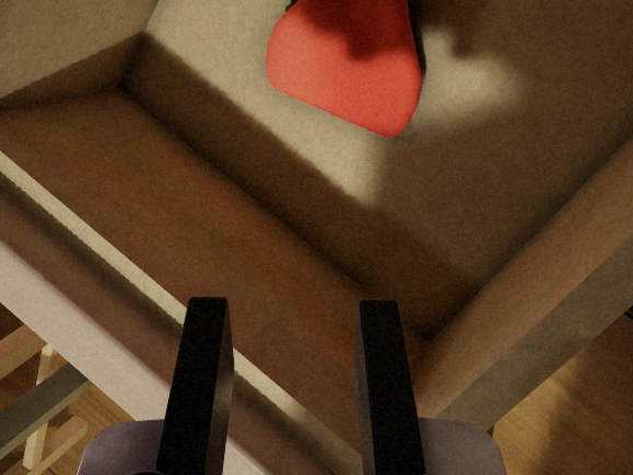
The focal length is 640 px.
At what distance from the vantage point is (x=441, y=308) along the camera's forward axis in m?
0.238

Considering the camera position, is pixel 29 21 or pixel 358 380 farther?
pixel 29 21

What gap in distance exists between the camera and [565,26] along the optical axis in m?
0.194

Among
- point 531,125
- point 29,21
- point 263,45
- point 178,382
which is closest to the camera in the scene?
point 178,382

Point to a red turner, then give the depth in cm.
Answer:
[340, 79], 21.3 cm

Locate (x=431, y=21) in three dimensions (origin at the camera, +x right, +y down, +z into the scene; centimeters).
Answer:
(3.7, -7.0, 20.7)

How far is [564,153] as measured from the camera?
0.676ft

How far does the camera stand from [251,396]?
184 mm

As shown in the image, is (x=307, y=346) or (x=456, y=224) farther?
(x=456, y=224)

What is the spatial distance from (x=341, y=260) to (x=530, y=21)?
0.105 metres

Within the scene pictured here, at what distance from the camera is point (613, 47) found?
0.192 meters

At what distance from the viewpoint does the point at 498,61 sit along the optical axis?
0.669 feet

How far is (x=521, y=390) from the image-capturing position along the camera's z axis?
0.155 meters

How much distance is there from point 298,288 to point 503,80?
0.096 metres

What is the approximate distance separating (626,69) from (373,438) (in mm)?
152

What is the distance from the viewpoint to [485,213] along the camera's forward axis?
221mm

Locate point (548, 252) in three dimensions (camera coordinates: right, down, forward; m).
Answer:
(0.067, 0.004, 0.184)

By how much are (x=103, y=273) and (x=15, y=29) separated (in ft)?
0.244
